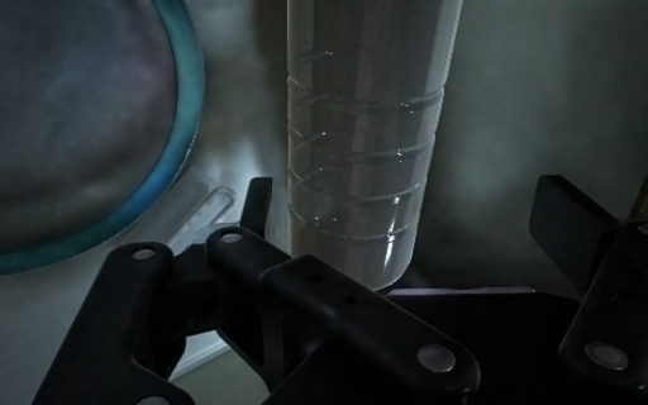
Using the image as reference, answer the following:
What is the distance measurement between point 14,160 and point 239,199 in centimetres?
10.5

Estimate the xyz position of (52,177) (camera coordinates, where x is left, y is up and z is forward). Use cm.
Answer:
(10.3, 0.9, 17.9)

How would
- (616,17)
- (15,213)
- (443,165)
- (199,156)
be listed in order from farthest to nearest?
(443,165) > (199,156) > (15,213) > (616,17)

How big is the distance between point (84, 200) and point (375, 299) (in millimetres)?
153

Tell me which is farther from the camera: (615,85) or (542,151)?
(542,151)

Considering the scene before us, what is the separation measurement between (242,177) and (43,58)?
4.17 inches

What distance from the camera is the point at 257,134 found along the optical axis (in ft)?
0.766

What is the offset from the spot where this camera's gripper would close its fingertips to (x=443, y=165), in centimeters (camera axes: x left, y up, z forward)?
(-3.7, 1.4, 8.0)

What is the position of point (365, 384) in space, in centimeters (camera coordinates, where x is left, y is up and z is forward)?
(-0.6, -2.8, 7.3)

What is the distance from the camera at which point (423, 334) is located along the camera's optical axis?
73 mm

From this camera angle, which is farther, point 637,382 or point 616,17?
point 616,17

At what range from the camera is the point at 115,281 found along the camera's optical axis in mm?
93

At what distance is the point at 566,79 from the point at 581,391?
0.427 ft

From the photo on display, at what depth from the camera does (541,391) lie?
72 mm

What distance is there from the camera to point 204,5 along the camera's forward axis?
18.9 cm

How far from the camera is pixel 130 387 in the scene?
69 millimetres

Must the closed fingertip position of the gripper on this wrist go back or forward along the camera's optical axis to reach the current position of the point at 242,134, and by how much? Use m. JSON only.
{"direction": "forward", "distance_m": 0.061}

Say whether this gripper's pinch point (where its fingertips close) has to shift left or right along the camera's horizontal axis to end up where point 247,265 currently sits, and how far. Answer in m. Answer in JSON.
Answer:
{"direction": "left", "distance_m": 0.042}

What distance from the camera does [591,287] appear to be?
85 millimetres

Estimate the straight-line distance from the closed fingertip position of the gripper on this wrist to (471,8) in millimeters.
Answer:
83

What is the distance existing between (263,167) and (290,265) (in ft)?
0.527

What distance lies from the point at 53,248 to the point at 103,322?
0.129 m

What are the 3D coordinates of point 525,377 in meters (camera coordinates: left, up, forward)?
(-0.032, -0.027, 0.074)

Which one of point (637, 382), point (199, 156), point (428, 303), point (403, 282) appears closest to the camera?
point (637, 382)

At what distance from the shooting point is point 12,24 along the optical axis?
148 mm

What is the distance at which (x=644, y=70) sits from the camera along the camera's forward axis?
0.142 m

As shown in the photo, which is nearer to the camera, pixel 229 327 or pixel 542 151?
pixel 229 327
